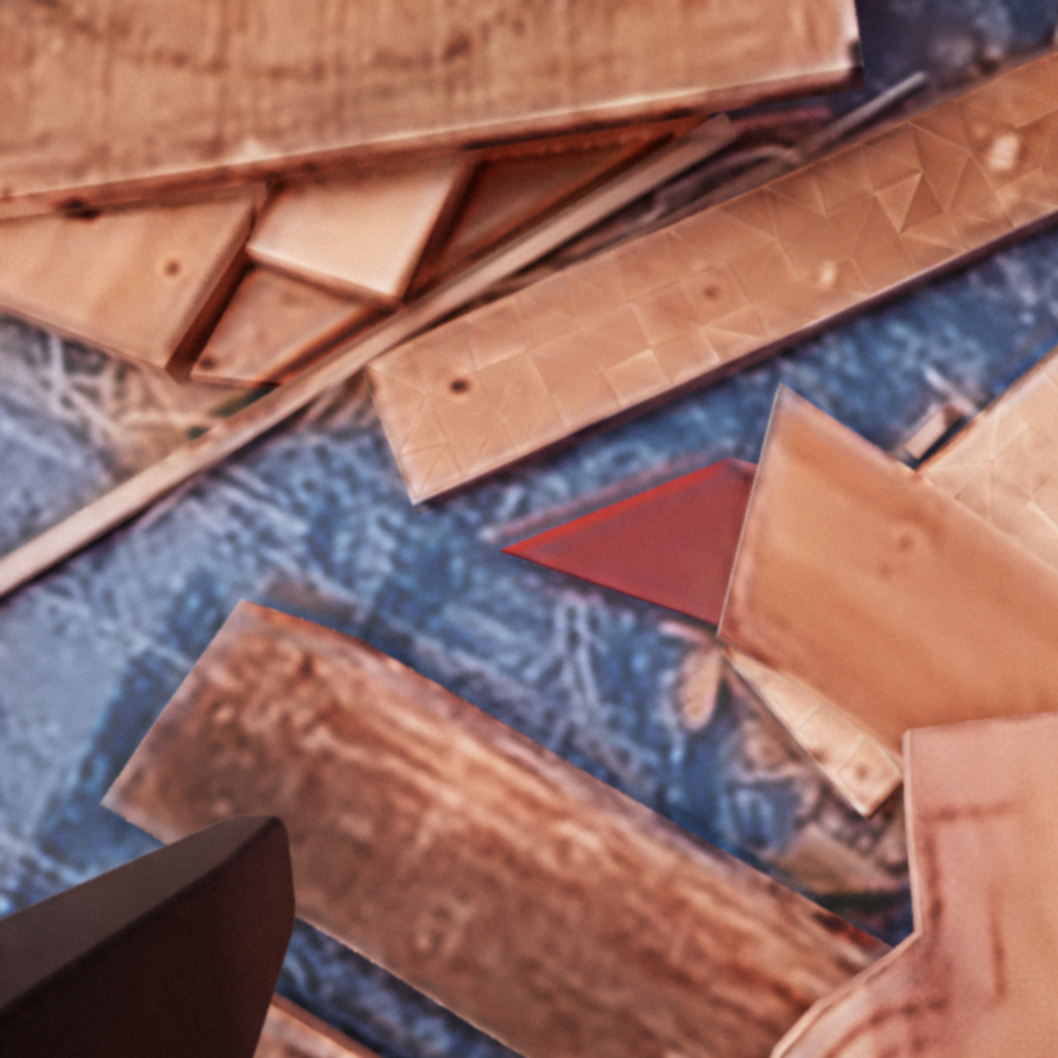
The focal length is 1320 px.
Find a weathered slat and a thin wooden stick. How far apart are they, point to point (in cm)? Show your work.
Weathered slat: pixel (575, 963), depth ≈ 25.5 cm
Thin wooden stick: pixel (516, 257), depth ≈ 28.7 cm
Difference across the image ≈ 14.6 cm
Depth difference = 28.7 - 25.5 = 3.2 cm
Distance = √(difference across the image² + depth difference²) = √(14.6² + 3.2²) = 14.9 cm
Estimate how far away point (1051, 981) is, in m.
0.248
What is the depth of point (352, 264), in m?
0.277
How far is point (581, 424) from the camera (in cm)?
28.1
